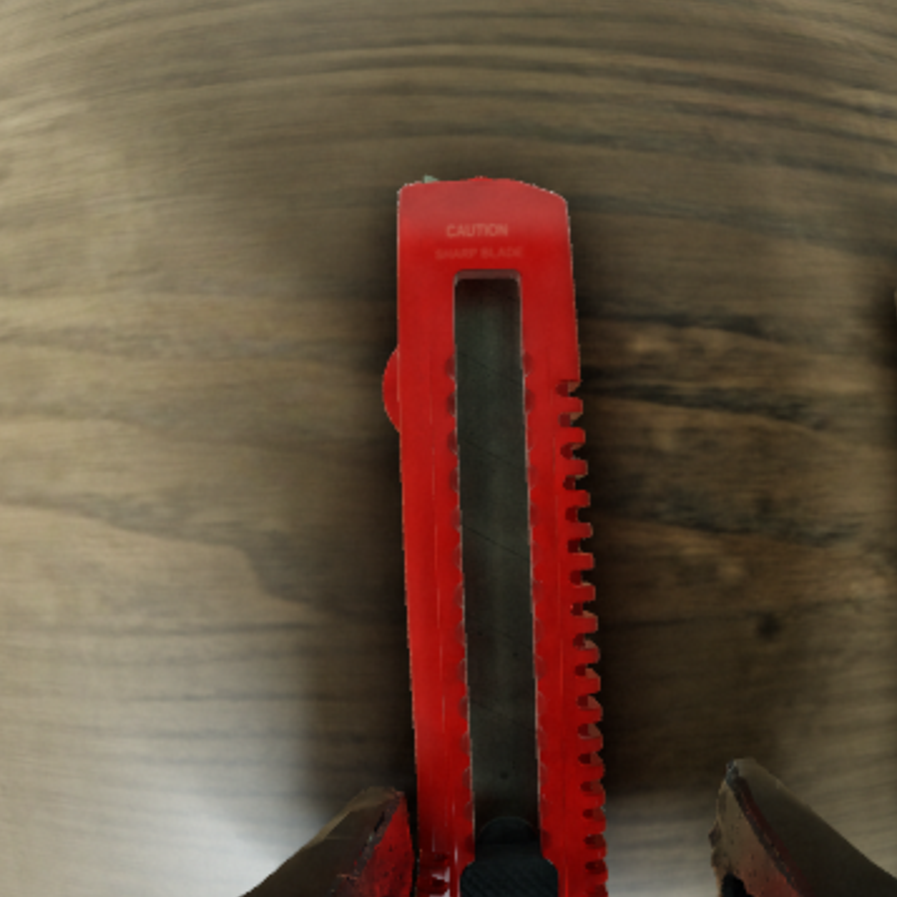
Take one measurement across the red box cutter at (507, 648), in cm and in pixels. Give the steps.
True span ≈ 2.4 cm
Endpoints: (410, 649), (597, 648)
Apparent span = √((597 − 410)² + (649 − 648)²) = 187 px
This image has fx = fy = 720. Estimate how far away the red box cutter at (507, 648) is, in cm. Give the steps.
Distance from the camera = focal length × true span ÷ apparent span = 720 × 2.4 ÷ 187 = 9.2 cm
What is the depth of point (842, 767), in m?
0.100
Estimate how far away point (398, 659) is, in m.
0.100
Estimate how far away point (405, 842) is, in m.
0.083
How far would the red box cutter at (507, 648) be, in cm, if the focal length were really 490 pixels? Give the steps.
Distance from the camera = focal length × true span ÷ apparent span = 490 × 2.4 ÷ 187 = 6.3 cm
